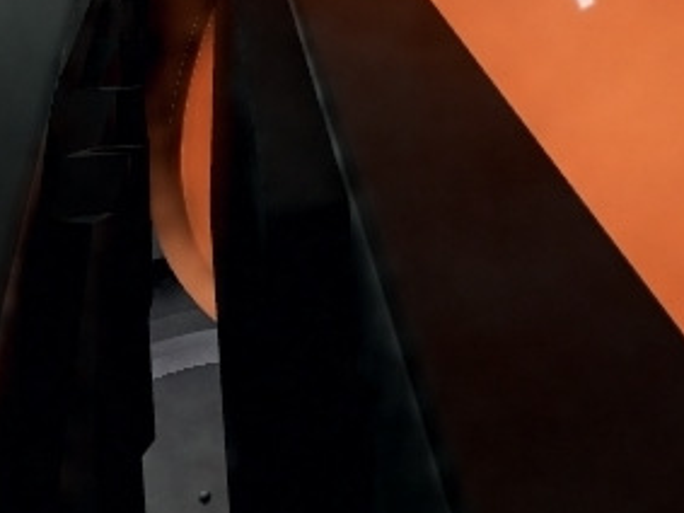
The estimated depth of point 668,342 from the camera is 30 millimeters.
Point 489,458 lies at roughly 25 millimeters from the camera.
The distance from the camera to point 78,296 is 34 millimeters.
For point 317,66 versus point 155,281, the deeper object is point 155,281.
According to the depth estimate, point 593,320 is 30 millimeters from the camera.
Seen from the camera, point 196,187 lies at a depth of 88 millimeters.
